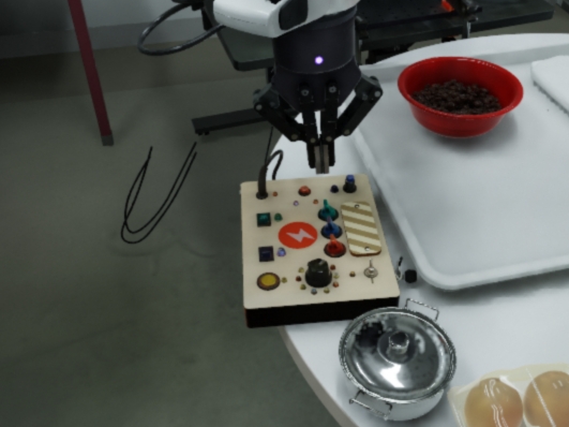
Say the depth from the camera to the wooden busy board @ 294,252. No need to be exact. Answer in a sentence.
The distance between the lens and the wooden busy board @ 294,252 is 0.6 m.
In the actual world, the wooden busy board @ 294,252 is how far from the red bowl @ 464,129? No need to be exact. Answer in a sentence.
A string stretched from the wooden busy board @ 294,252 to the red bowl @ 464,129 would measure 0.3 m.
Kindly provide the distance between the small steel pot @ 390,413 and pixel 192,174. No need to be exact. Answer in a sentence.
The distance separating the small steel pot @ 390,413 and pixel 192,174 is roughly 1.6 m.
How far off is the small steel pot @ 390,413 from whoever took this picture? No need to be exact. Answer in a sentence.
From the lens, the small steel pot @ 390,413 is about 0.5 m away.
